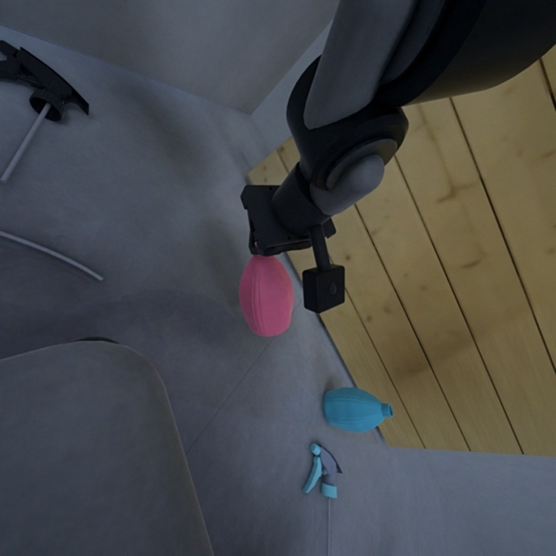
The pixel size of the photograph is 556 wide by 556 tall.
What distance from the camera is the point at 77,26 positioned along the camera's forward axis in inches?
12.05

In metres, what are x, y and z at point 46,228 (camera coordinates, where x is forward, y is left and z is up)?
(0.236, 0.260, 0.055)

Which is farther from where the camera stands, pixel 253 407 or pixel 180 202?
pixel 180 202

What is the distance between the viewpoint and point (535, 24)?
0.069m

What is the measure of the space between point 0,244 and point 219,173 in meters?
0.381

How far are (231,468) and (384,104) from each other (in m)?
0.422

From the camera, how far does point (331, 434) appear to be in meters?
0.490

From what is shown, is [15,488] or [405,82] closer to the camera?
[15,488]

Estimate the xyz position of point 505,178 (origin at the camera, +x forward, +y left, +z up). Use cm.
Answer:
(35.4, -38.4, 16.8)

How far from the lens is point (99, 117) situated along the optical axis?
12.71 inches

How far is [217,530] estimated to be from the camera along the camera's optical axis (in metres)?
0.263

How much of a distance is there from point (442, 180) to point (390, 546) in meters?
0.853

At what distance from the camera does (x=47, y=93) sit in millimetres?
255

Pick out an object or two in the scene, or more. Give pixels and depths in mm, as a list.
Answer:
- pink spray bottle (272,287): 296 mm
- blue spray bottle (351,417): 441 mm
- black trigger sprayer (52,95): 259 mm

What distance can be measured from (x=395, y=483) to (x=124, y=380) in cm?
90.2

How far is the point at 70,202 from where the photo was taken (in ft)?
0.853

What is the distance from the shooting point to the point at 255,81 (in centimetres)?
59.3

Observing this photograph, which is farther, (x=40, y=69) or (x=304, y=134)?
(x=40, y=69)
